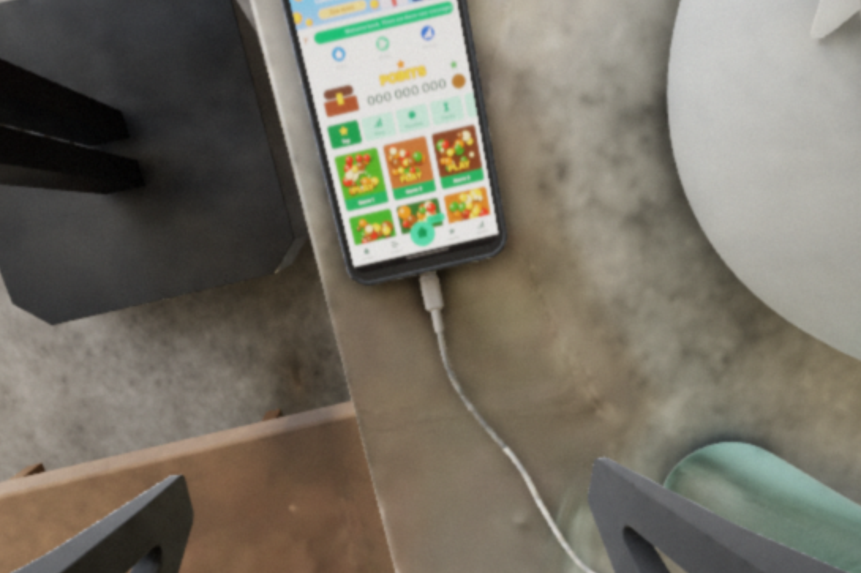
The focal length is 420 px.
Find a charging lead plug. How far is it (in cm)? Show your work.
Position in the image: (430, 278)
Edges: (427, 273), (439, 331)
Size in the image = √((439 - 427)² + (331 - 273)²) = 59 px
Actual size ≈ 3.0 cm
Depth = focal length × actual size / size in the image = 420 × 3.0 / 59 = 21.4 cm
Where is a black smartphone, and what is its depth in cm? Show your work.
Position in the image: (375, 27)
Edges: (306, 103), (478, 63)
Size in the image = √((478 - 306)² + (103 - 63)²) = 177 px
Actual size ≈ 7.9 cm
Depth = focal length × actual size / size in the image = 420 × 7.9 / 177 = 18.7 cm
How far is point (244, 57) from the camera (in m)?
0.816
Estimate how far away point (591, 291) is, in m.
0.222
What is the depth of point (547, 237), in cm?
21.6
